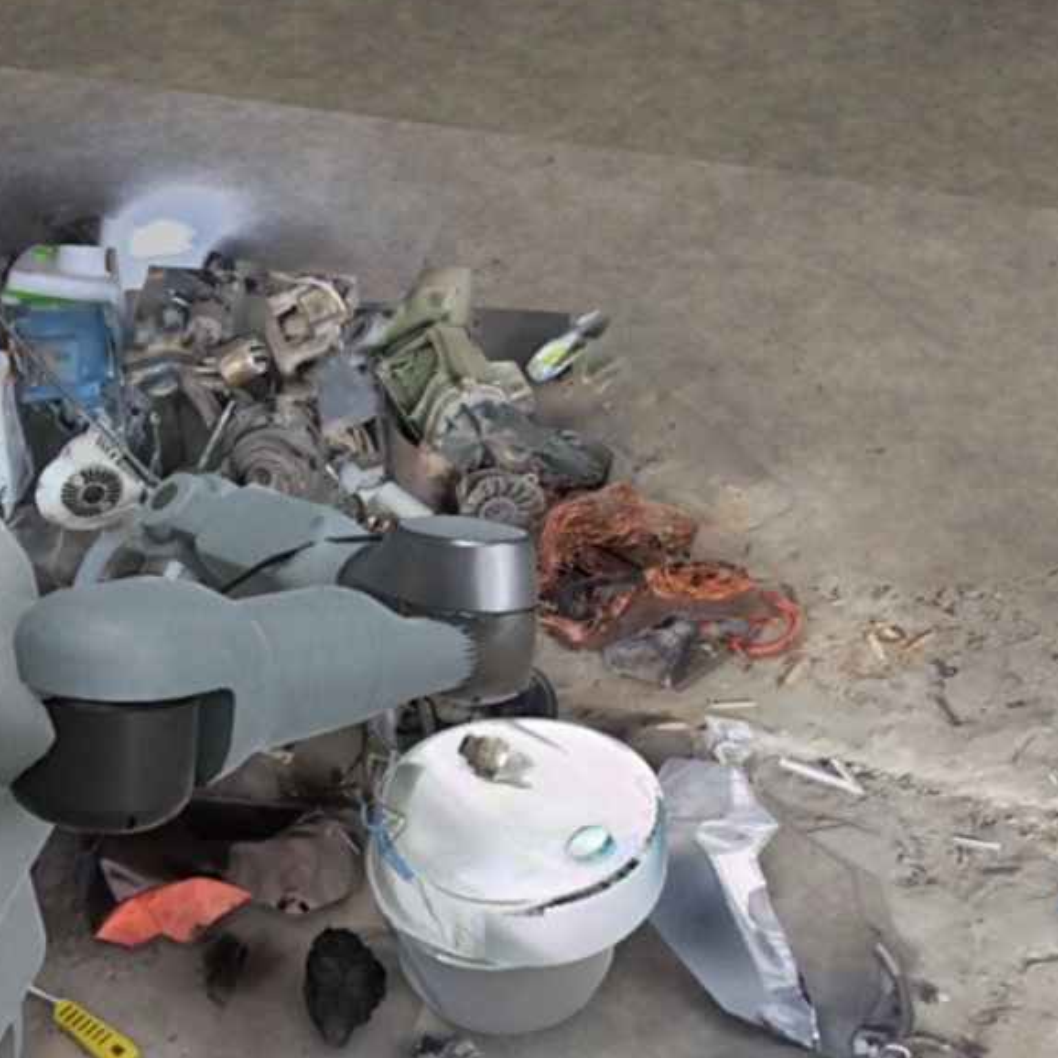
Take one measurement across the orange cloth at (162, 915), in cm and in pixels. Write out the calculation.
Actual size: about 12.8 cm
Edge pixels: (102, 926), (239, 903)
Size in the image = sqrt((239 - 102)^2 + (926 - 903)^2) = 139 px
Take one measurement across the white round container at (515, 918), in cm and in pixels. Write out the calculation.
Actual size: about 27.7 cm
Edge pixels: (515, 717), (515, 1033)
Size in the image = 1033 - 717 = 316 px
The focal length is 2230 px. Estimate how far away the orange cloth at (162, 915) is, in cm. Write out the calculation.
Depth = focal length * actual size / size in the image = 2230 * 12.8 / 139 = 205.4 cm
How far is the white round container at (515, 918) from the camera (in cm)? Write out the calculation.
Depth = focal length * actual size / size in the image = 2230 * 27.7 / 316 = 195.5 cm
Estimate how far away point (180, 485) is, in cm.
173.0
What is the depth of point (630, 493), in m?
2.339
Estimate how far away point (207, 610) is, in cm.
120.4
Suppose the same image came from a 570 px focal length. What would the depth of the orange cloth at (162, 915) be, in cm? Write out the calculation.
Depth = focal length * actual size / size in the image = 570 * 12.8 / 139 = 52.5 cm
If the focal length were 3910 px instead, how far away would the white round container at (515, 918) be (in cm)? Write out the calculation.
Depth = focal length * actual size / size in the image = 3910 * 27.7 / 316 = 342.7 cm
